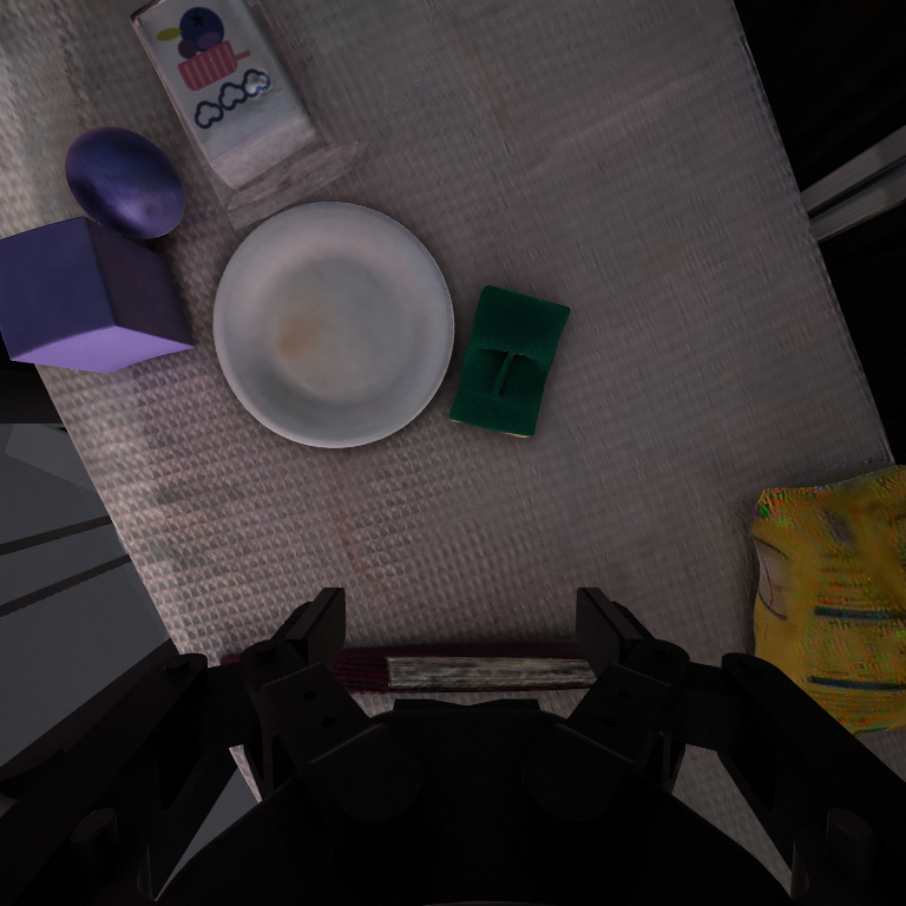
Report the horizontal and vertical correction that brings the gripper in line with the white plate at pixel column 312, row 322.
left: 10.9 cm and up: 14.4 cm
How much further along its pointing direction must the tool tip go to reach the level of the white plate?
15.8 cm
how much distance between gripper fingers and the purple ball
31.3 cm
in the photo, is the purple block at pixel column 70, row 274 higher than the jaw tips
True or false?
true
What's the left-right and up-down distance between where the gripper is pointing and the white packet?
left: 14.5 cm and up: 27.3 cm
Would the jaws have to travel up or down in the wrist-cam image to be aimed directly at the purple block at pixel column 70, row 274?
up
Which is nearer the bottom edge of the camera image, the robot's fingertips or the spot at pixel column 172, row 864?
the spot at pixel column 172, row 864
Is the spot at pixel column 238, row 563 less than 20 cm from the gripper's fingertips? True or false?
false
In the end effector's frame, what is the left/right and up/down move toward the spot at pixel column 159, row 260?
left: 21.6 cm and up: 18.7 cm
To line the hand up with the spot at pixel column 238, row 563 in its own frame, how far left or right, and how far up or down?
left: 17.3 cm and down: 4.2 cm
